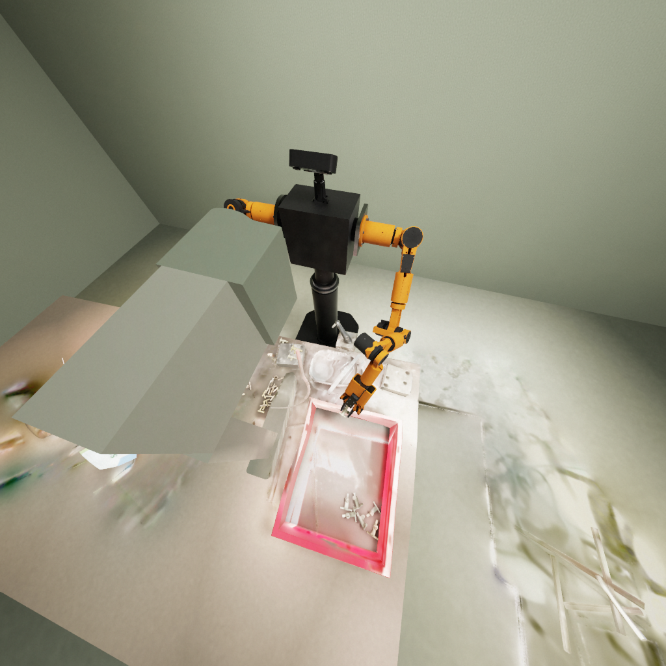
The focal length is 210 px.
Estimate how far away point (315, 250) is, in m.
0.91
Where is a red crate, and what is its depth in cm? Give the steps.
Location: (320, 526)
Edge pixels: (289, 470), (396, 499)
Span in the image = √((396 − 289)² + (499 − 470)²) = 111 px
Real span ≈ 40.6 cm
Distance from the camera = focal length × real span ÷ span in the image = 210 × 40.6 ÷ 111 = 76.8 cm
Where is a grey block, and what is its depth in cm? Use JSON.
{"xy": [283, 356], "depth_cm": 114.3}
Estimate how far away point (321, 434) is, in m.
0.95
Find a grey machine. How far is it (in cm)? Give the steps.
Location: (198, 363)
Edge pixels: (141, 453), (199, 221)
Span in the image = √((199 − 141)² + (453 − 221)²) = 239 px
Real span ≈ 44.0 cm
Distance from the camera = focal length × real span ÷ span in the image = 210 × 44.0 ÷ 239 = 38.7 cm
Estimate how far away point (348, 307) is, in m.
2.35
